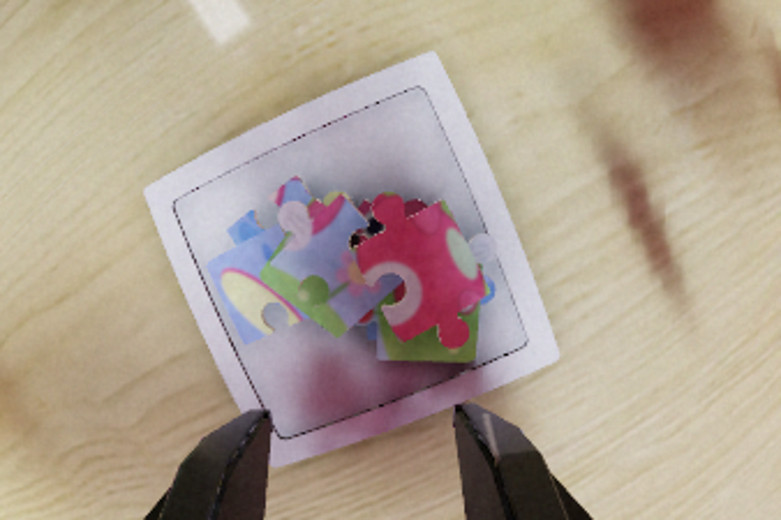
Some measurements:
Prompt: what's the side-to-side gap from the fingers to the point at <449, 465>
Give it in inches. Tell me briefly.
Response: Just about 1.2 inches right.

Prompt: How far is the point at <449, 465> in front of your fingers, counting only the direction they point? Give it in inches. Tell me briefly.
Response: Approx. 1.6 inches.

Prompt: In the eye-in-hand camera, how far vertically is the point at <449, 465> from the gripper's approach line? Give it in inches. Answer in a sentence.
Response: You need 2.3 inches down.

